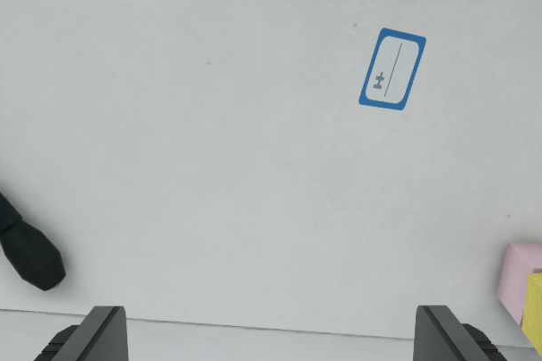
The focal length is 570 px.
For alignment with the spot at (x=185, y=53), the direction of travel is left.
The end effector points straight at the spot at (x=176, y=182) after shifting 5.2 cm left and 1.2 cm up.
The along-axis distance from the fingertips to the spot at (x=322, y=212) works out to 17.1 cm.
From the wrist cam's viewpoint, getting the tool on the spot at (x=185, y=53) means going up.
